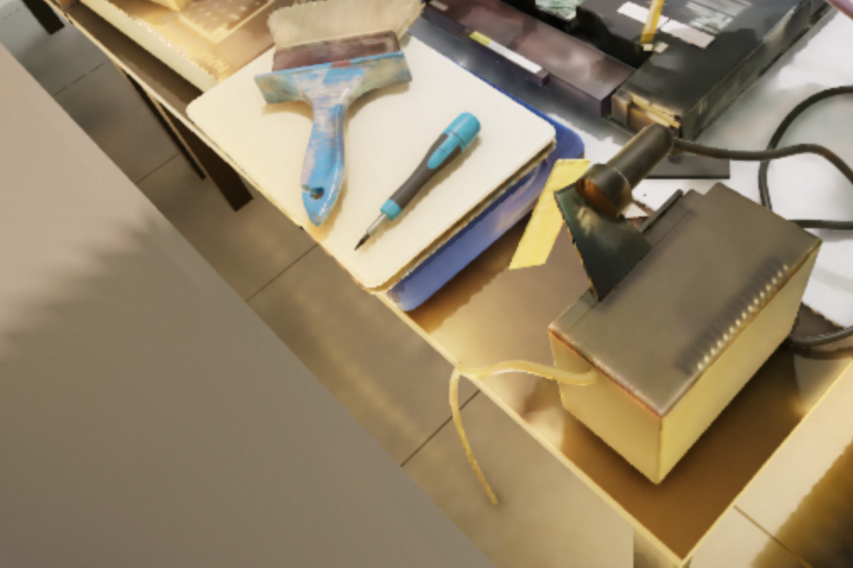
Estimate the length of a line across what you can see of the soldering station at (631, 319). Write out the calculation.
True size: about 13.7 cm
Edges: (577, 418), (701, 194)
Size in pixels = sqrt((701 - 577)^2 + (418 - 194)^2) = 256 px
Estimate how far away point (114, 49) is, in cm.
71.1
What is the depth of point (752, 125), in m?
0.53
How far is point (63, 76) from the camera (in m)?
1.21
